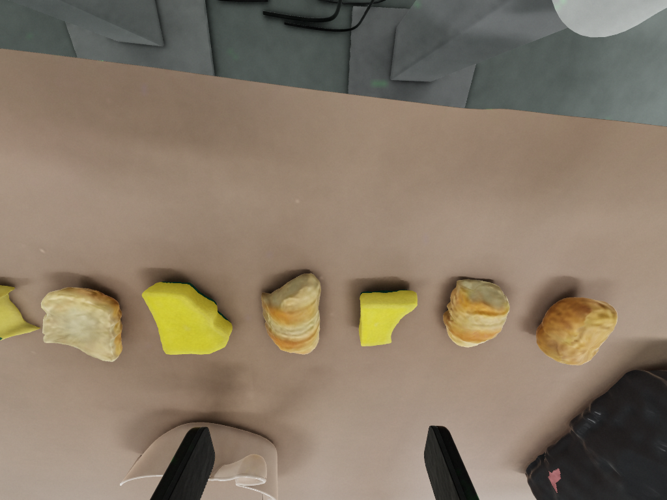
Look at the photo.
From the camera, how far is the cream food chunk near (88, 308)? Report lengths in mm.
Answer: approx. 214 mm
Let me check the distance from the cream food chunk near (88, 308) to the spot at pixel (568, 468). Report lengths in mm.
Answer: approx. 682 mm
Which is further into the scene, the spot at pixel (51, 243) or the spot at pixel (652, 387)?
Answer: the spot at pixel (652, 387)
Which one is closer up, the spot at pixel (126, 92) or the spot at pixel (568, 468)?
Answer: the spot at pixel (126, 92)
